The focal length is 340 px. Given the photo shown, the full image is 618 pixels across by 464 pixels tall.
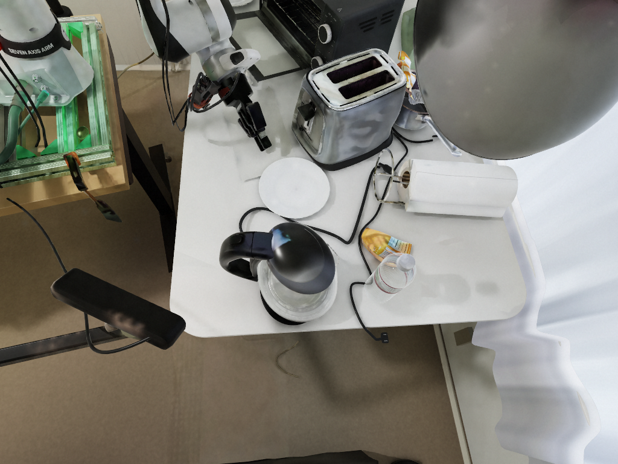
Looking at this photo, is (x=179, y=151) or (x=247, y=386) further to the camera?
(x=179, y=151)

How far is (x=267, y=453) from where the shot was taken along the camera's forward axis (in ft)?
4.084

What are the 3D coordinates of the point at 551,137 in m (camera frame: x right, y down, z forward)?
(0.193, -0.075, 0.271)

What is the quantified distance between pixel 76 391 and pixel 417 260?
4.370ft

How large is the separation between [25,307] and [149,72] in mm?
1357

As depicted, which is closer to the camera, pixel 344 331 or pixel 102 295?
pixel 102 295

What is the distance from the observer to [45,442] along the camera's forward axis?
120.7 cm

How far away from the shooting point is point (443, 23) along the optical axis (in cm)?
25.4

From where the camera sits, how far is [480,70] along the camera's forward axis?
0.245 meters

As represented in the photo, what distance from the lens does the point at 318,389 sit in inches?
52.92

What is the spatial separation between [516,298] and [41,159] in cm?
112.5

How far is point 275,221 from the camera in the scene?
0.802 metres

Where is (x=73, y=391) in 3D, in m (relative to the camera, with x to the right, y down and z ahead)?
(-0.878, 0.594, 1.277)

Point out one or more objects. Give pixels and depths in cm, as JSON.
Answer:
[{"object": "glass kettle", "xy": [297, 255], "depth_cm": 53.6}, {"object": "paper towel roll", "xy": [433, 190], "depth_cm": 76.6}, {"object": "silver toaster", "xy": [367, 99], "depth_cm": 73.2}, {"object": "white plate", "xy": [296, 196], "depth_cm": 82.9}, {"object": "clear water bottle", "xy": [392, 277], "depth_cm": 59.5}]

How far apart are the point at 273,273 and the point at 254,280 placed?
0.152m

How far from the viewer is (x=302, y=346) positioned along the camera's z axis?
1.404 meters

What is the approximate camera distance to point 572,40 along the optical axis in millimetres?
220
